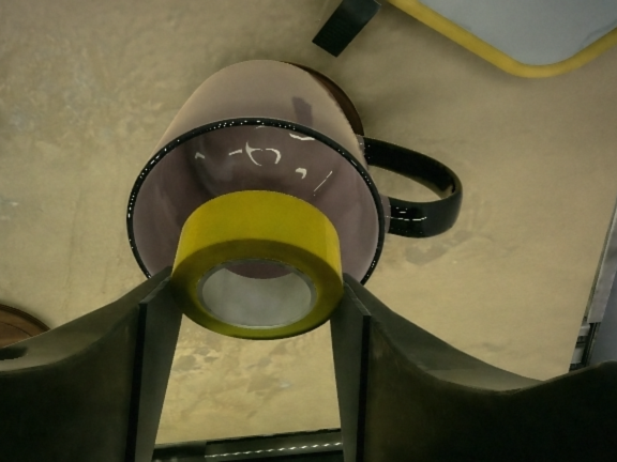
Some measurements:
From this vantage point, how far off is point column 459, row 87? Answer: 22.9 cm
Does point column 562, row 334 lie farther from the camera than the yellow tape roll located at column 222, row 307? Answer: Yes
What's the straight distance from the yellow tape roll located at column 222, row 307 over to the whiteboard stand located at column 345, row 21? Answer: 11.9 cm
